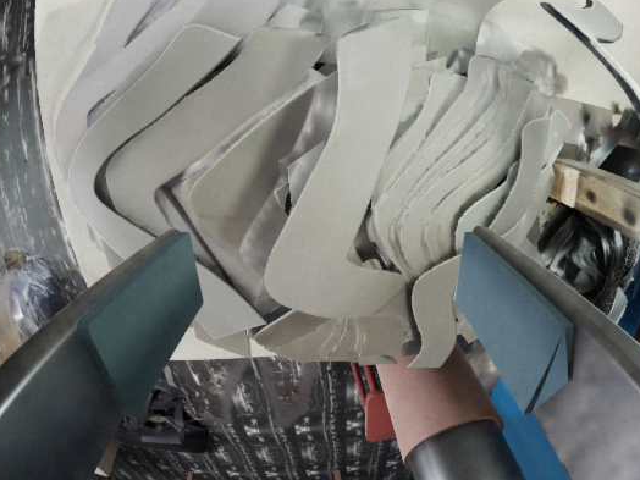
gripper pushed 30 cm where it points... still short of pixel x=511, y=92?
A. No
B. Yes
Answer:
A
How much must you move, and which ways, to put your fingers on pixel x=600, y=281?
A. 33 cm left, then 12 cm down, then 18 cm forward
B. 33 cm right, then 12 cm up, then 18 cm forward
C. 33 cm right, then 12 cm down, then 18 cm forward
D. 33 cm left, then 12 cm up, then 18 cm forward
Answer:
C
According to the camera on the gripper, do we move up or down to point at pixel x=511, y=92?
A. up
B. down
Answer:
A
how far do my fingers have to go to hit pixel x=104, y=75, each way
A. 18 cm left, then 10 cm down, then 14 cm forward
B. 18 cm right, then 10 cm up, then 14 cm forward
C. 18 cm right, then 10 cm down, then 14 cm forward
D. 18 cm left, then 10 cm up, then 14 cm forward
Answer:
D
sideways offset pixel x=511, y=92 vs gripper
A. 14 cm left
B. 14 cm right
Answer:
B
